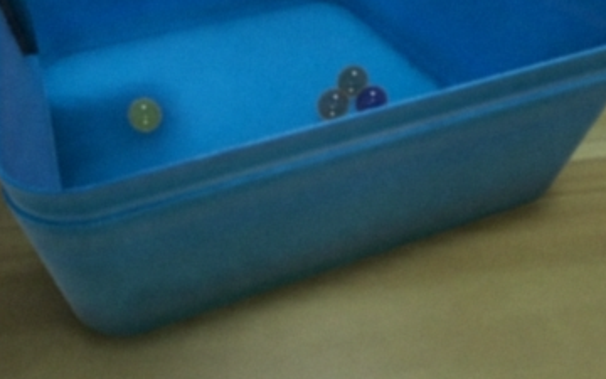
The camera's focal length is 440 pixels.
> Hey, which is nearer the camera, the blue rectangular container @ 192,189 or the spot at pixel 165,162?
blue rectangular container @ 192,189
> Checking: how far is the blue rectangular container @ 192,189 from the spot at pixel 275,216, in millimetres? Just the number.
27
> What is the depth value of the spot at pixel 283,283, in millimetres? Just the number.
144
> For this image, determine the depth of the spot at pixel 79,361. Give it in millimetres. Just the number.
120
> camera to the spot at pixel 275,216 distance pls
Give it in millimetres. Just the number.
118
